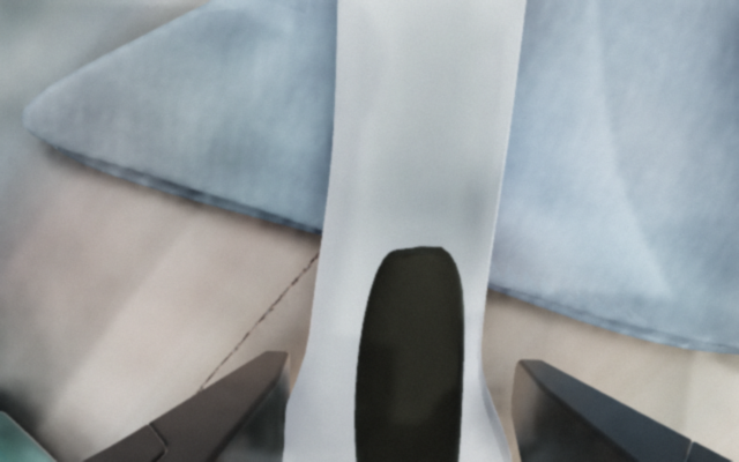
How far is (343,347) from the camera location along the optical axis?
0.307ft

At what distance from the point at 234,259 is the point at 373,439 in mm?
45

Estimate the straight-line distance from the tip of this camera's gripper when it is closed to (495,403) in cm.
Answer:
2.9

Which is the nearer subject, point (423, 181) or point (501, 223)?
point (423, 181)

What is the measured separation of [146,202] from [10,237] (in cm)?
2.6

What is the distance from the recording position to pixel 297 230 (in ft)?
0.40

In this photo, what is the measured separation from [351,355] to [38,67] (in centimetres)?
7.5

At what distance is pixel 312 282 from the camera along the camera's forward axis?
0.403 ft

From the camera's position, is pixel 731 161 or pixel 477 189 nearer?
pixel 477 189

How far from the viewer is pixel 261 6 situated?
10.3 centimetres

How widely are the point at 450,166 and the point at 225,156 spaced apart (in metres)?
0.04

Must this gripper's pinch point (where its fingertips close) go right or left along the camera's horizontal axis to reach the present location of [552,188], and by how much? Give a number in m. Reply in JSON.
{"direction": "right", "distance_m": 0.027}

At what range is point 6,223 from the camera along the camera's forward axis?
0.12 m

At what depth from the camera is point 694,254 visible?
114mm

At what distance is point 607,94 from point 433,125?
38 millimetres

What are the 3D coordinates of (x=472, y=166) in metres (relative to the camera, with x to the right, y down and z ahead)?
(0.014, -0.009, 0.086)

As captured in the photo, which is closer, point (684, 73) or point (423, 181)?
point (423, 181)

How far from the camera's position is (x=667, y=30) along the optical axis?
0.10 meters

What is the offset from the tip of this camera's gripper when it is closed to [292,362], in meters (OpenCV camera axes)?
(-0.019, -0.001, 0.016)

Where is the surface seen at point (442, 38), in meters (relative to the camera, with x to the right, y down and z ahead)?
(0.009, -0.024, 0.080)

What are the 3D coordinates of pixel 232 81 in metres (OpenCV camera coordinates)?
(-0.022, -0.024, 0.105)

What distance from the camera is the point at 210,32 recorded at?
0.10 m

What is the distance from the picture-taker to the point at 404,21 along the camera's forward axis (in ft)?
0.26

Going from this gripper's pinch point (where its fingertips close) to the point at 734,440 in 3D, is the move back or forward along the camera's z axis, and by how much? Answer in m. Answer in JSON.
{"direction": "forward", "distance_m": 0.021}

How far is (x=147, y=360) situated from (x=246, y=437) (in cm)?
5.5
